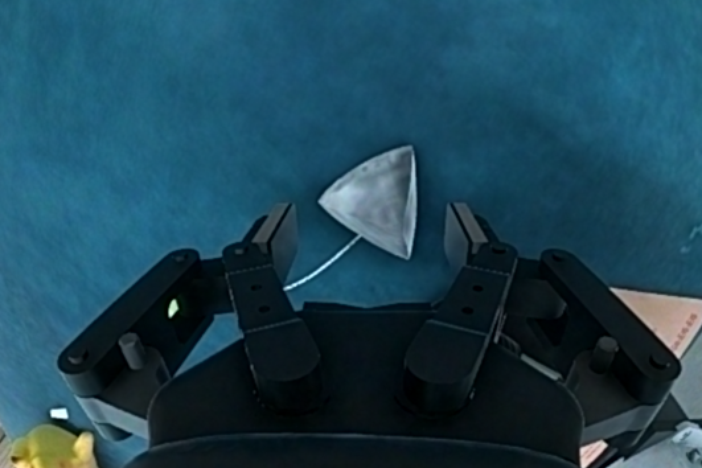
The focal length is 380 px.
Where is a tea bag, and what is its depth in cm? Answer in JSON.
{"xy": [374, 184], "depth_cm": 16.5}
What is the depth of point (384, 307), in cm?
8.8
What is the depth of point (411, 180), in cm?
16.1
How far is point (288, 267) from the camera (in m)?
0.14
